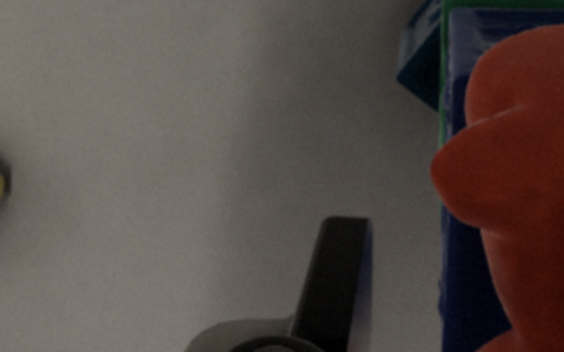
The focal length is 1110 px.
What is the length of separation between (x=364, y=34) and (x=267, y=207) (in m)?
0.068

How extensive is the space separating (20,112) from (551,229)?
257 millimetres

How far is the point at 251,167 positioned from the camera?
14.49 inches

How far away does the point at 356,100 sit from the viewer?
0.355 metres

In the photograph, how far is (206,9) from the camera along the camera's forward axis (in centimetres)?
35.0

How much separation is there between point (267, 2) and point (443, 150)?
0.210 m

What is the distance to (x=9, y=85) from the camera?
368 millimetres

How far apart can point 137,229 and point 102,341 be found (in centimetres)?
4.6

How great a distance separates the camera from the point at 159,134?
36.8 centimetres

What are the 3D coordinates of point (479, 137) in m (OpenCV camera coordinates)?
(0.026, -0.005, 0.147)

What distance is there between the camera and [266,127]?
36.2cm

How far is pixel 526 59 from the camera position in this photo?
16.3 cm

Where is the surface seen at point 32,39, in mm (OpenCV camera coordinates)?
(-79, -43, 361)

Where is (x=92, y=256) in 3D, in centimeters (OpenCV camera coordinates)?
(-6.4, 2.7, 38.7)

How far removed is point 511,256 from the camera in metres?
0.150

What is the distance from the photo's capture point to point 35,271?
392mm

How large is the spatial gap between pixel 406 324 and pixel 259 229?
2.39 inches
